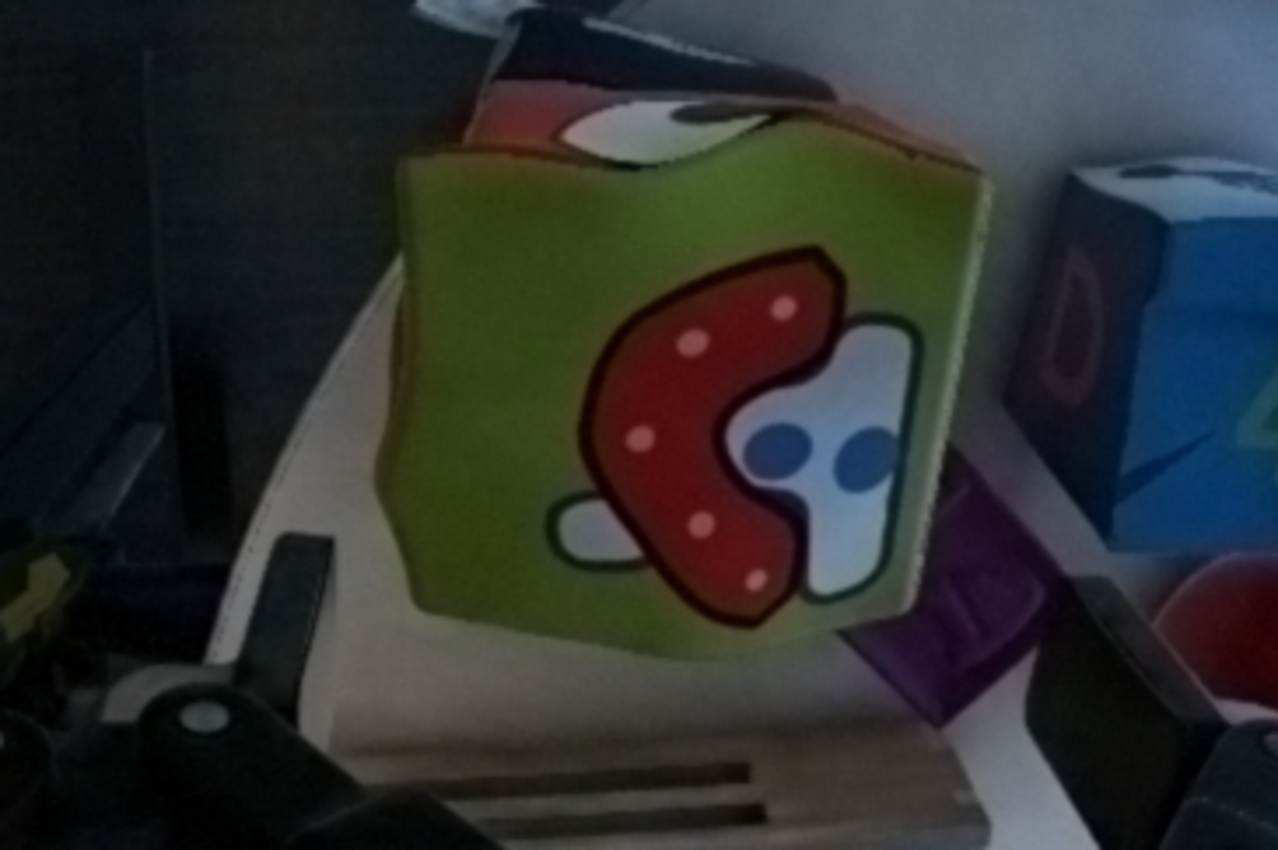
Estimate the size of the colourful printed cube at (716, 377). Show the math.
Actual span ≈ 8.4 cm
Endpoints: (389, 354), (955, 395)
Span in pixels = √((955 − 389)² + (395 − 354)²) = 567 px
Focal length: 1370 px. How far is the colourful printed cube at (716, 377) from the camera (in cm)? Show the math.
Distance from the camera = focal length × actual span ÷ span in pixels = 1370 × 8.4 ÷ 567 = 20.3 cm
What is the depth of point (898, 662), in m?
0.340
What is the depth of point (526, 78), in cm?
26.4
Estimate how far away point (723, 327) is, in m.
0.191
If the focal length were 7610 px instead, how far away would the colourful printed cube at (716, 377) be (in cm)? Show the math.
Distance from the camera = focal length × actual span ÷ span in pixels = 7610 × 8.4 ÷ 567 = 112.7 cm
